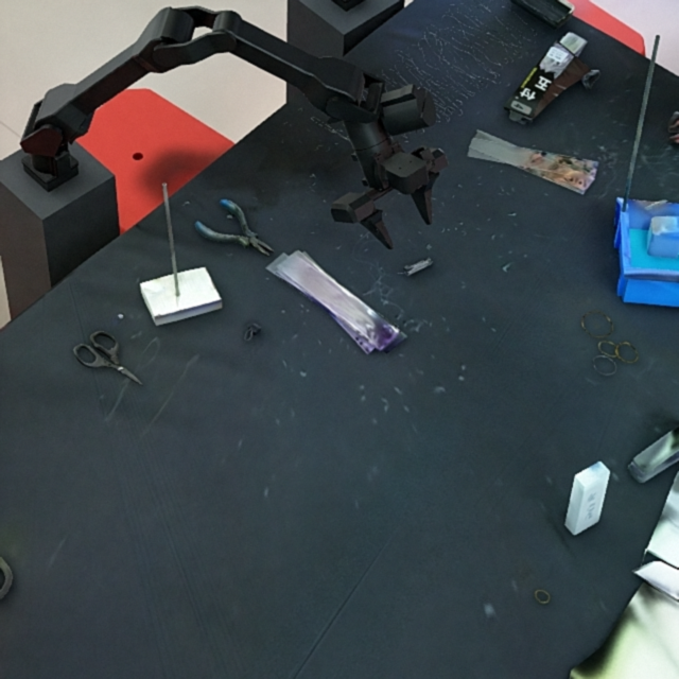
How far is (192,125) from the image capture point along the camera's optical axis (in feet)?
11.540

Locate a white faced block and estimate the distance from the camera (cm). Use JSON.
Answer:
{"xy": [195, 295], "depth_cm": 285.5}

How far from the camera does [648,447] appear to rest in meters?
2.696

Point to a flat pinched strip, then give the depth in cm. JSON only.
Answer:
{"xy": [494, 144], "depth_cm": 308.8}

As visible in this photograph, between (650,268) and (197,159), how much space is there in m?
0.968

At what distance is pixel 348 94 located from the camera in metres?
2.750

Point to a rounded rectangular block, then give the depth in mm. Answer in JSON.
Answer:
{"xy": [659, 457], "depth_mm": 2683}

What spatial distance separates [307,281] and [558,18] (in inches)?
28.08

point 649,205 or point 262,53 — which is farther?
point 649,205

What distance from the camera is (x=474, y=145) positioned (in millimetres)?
3085

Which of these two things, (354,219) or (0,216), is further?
(0,216)

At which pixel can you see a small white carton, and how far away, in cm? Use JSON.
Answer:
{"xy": [582, 495], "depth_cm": 256.4}

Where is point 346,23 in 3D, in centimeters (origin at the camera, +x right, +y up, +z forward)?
(1.1, 52.2, 325.4)

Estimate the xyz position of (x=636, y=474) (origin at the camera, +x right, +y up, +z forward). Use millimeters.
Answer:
(405, -185, 2691)

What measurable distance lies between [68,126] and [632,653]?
1.116 meters

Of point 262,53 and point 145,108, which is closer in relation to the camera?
point 262,53

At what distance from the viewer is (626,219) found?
2.889 m

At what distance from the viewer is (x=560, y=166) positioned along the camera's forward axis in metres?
3.064

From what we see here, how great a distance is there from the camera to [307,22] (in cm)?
330.4

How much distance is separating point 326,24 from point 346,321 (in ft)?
2.119

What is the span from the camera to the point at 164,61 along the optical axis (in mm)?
2743
